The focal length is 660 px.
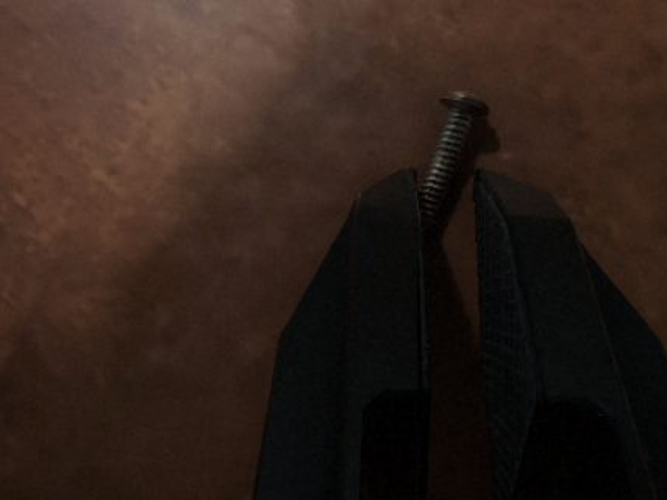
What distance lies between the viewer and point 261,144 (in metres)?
0.111

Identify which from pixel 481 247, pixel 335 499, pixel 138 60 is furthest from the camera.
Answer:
pixel 138 60

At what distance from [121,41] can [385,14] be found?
0.150 feet

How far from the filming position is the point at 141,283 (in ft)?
0.362

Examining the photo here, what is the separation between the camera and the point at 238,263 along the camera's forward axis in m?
0.109

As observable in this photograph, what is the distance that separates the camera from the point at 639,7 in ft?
0.352

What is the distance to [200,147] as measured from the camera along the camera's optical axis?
0.367 feet

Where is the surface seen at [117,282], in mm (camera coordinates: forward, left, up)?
(111, 36, -5)

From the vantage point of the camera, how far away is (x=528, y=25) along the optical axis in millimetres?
109

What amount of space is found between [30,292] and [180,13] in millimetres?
54

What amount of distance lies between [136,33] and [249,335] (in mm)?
56

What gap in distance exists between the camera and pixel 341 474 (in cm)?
5.1

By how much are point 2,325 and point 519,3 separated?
102 mm

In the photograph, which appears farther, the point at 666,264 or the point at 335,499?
the point at 666,264

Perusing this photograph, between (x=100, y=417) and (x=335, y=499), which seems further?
(x=100, y=417)

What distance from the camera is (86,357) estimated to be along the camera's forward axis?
0.360ft

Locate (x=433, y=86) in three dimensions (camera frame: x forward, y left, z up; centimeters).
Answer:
(10.9, -1.7, 2.7)

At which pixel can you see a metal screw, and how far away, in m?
(444, 169), 0.102 m
